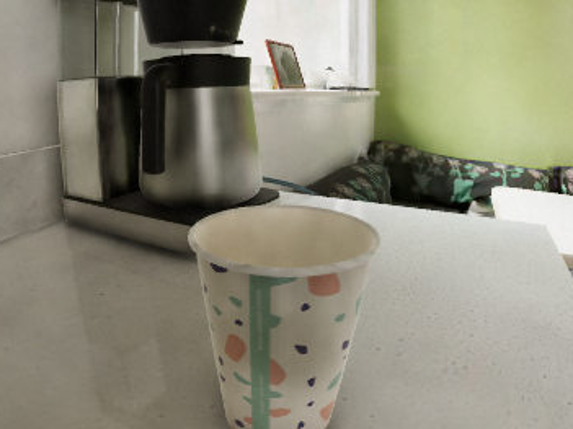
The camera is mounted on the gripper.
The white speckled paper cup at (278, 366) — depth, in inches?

~7.1 inches

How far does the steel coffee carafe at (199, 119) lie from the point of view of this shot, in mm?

~451 millimeters

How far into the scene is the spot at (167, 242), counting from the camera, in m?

~0.454 meters

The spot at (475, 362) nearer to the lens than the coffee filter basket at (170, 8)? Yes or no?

yes

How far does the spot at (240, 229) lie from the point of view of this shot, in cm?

~23.6 centimeters

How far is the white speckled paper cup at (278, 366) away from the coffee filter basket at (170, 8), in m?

~0.384 meters

